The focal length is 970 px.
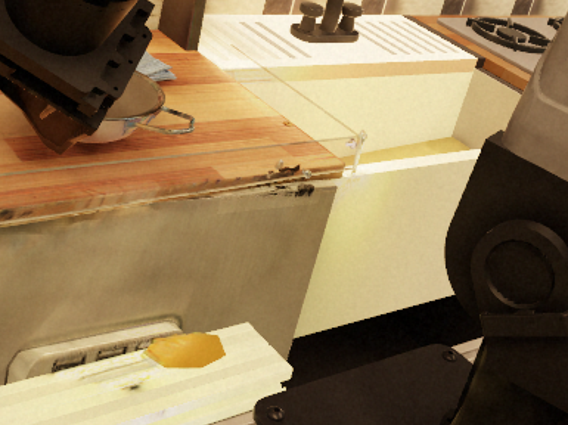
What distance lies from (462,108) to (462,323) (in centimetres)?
23.0

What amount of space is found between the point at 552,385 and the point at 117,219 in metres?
0.311

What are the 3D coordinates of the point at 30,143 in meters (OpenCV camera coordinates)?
(-0.154, -0.042, 0.591)

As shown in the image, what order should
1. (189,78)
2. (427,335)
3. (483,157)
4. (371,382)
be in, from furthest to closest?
(427,335) > (189,78) > (371,382) > (483,157)

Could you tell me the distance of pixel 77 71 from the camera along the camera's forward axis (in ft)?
1.599

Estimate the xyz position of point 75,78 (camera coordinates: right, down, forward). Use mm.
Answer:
(-104, -67, 485)

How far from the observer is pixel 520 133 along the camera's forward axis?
0.326 m

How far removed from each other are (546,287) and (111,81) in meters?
0.265

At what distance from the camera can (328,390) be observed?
1.506 ft

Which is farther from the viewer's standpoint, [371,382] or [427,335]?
[427,335]

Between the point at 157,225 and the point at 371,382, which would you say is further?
the point at 157,225

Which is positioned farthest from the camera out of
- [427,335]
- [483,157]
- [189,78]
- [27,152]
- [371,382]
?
[427,335]

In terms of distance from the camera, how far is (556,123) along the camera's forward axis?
31.9 centimetres

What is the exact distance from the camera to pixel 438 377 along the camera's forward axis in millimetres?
489

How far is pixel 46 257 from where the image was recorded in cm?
56.5

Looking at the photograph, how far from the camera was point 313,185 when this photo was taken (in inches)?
25.72

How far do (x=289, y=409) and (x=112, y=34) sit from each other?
0.214 meters

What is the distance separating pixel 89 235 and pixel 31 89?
10.8 cm

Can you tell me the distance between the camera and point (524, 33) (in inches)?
42.70

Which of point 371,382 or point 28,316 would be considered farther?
point 28,316

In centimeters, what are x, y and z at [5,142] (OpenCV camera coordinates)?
(-16.7, -4.2, 58.5)

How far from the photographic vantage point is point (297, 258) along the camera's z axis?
679 mm
